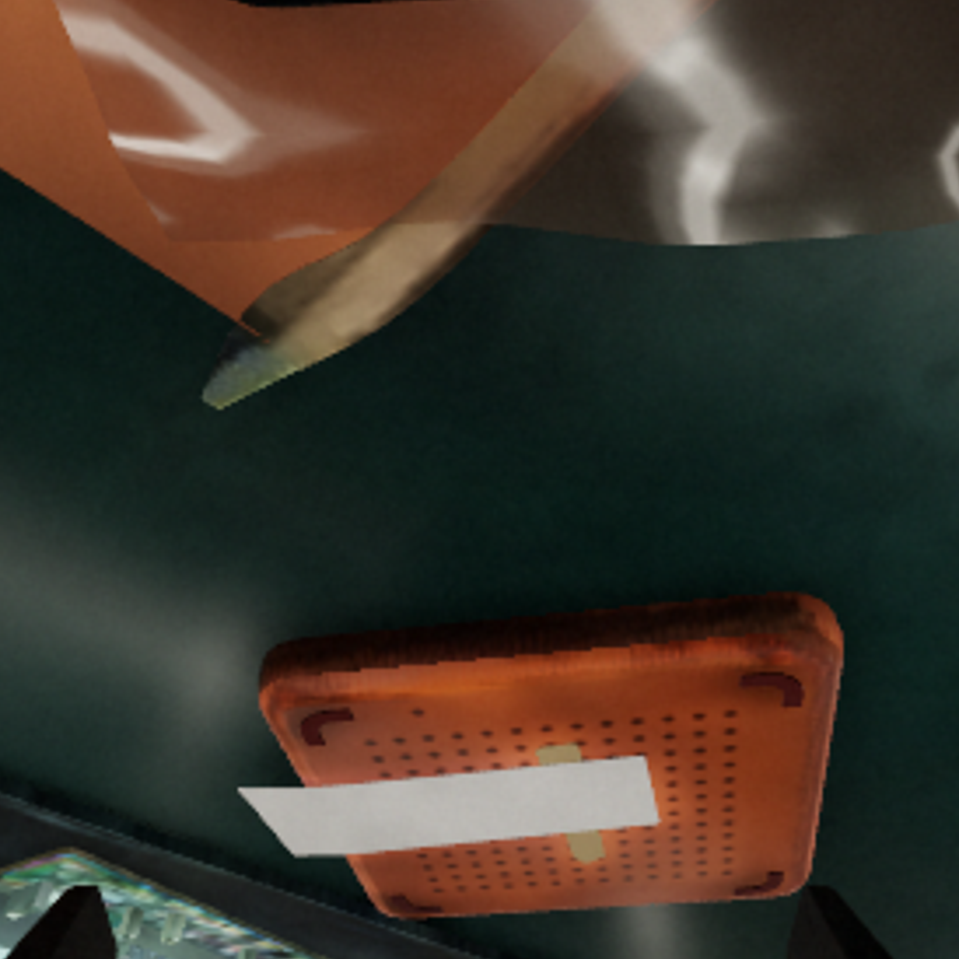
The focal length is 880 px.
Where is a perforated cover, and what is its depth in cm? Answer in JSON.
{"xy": [607, 698], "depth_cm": 18.6}
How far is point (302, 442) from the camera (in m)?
0.158
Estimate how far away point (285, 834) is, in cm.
22.8
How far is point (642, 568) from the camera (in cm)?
17.9
